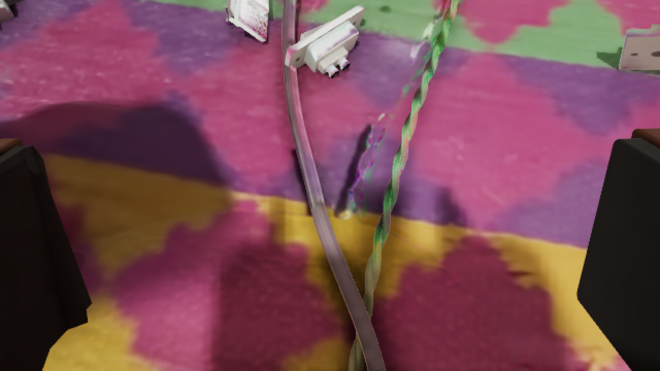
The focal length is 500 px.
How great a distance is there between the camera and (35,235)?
0.203ft

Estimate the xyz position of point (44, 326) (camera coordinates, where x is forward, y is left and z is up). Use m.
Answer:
(0.063, 0.036, -0.018)

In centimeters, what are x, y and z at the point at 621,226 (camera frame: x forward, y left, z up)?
(6.3, -3.6, -0.5)

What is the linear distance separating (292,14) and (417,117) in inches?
3.79

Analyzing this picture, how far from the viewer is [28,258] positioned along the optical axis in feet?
0.197

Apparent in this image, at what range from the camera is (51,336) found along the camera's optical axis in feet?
0.213

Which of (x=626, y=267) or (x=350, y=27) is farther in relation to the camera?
(x=350, y=27)

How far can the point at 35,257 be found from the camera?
0.062 metres

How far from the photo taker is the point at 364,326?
0.228m

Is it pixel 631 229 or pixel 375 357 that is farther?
pixel 375 357

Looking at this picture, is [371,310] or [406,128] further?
[406,128]

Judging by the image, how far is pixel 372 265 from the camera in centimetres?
24.5

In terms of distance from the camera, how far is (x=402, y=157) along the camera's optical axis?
268mm

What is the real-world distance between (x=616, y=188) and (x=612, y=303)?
1.5cm

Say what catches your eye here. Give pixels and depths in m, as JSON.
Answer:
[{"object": "cable", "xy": [349, 292], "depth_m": 0.233}, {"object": "white switch", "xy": [320, 48], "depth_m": 0.279}]

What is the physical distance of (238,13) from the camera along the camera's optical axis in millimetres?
285

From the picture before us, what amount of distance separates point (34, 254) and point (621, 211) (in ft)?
0.239

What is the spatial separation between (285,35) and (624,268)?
25.7cm
